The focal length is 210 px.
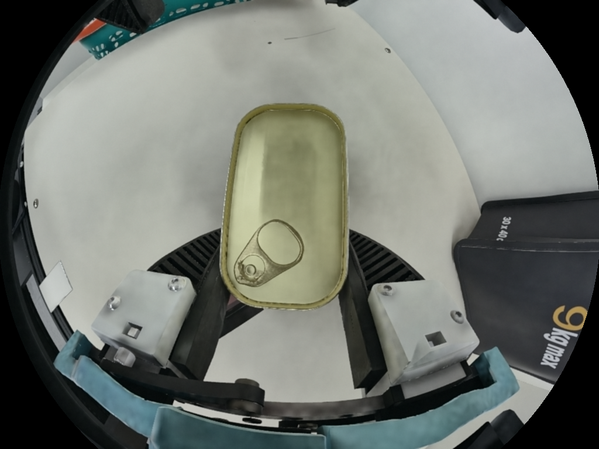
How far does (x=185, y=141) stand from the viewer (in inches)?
6.31

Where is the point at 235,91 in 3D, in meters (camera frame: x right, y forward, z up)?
(-0.065, 0.174, 0.135)

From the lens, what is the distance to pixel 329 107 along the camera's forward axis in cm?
20.2

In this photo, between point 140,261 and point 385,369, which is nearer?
point 385,369

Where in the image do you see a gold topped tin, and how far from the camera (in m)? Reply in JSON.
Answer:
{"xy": [297, 241], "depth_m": 0.089}

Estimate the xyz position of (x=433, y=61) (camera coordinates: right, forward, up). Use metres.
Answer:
(0.212, 0.207, 0.259)

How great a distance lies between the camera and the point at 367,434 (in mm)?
20

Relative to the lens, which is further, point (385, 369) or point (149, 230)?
point (149, 230)

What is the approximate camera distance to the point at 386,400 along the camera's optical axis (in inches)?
1.60

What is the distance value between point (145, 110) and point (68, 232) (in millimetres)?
153

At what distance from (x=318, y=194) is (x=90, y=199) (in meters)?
0.218

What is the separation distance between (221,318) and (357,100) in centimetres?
25.5

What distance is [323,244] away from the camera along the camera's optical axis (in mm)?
89

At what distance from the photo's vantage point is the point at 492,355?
0.040m

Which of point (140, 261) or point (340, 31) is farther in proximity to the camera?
point (340, 31)

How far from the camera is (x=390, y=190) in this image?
0.218 metres

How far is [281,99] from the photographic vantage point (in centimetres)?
18.7

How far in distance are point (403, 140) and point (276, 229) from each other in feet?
0.754
